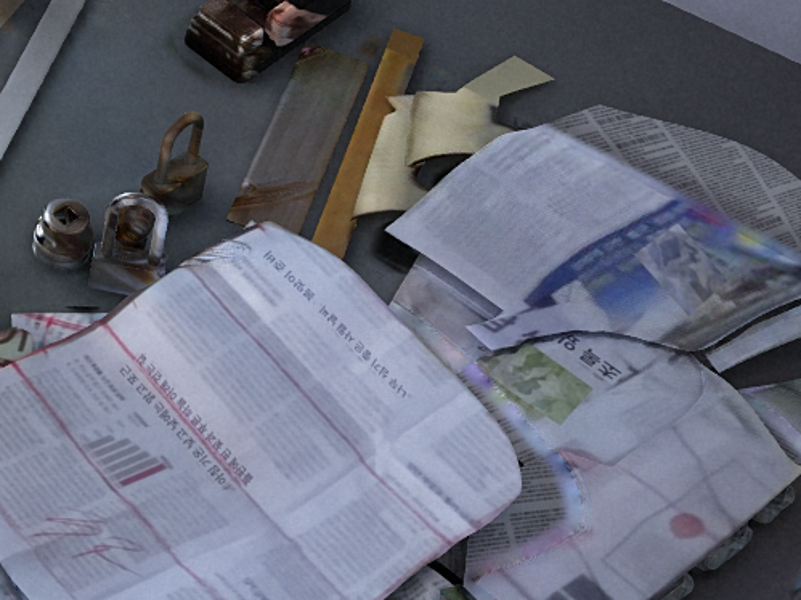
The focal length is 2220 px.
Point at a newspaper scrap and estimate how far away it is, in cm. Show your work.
Location: (572, 573)
Edge pixels: (574, 454), (677, 579)
Size in the image = √((677 - 574)² + (579 - 454)²) = 162 px
True size ≈ 11.9 cm
Depth = focal length × true size / size in the image = 2220 × 11.9 / 162 = 163.1 cm
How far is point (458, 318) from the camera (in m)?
1.68
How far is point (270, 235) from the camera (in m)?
1.62
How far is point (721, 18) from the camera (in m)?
1.91
